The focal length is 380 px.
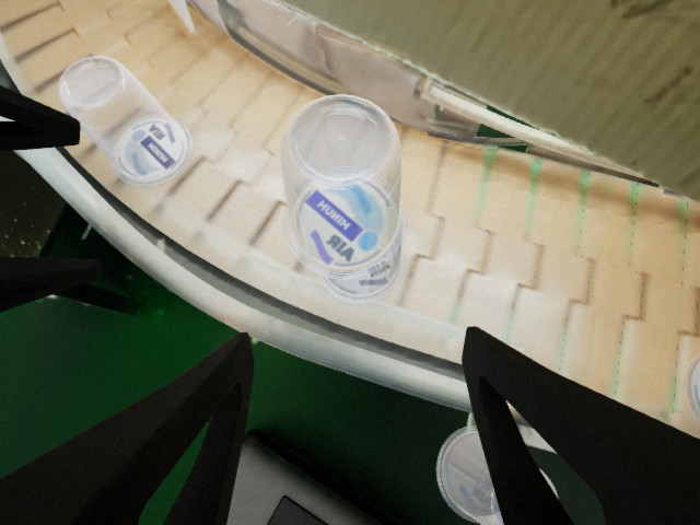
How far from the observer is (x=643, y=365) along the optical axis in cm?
26.4

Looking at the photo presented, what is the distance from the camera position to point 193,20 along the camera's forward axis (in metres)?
0.354

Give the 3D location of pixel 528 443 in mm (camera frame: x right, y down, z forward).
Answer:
(106, 108, 226)

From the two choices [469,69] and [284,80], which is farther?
[284,80]

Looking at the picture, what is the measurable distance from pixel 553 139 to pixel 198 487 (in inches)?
11.61

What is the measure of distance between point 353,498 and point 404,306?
72.9cm

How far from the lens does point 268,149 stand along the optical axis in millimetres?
315

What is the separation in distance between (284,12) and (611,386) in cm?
35.9

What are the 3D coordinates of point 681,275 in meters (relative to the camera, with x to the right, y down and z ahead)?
(0.246, 0.009, 0.282)

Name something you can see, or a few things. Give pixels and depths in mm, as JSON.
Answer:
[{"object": "curved guide rail", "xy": [219, 304], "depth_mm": 225}, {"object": "clear plastic water cup", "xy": [132, 119], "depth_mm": 254}]

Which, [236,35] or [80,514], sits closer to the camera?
[80,514]

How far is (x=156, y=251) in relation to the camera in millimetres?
237

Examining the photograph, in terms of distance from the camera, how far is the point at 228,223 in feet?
0.971

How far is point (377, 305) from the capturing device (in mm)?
277

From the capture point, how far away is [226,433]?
0.320 feet

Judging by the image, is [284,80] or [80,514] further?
[284,80]

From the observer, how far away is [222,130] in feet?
1.050

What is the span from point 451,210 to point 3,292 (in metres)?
0.264
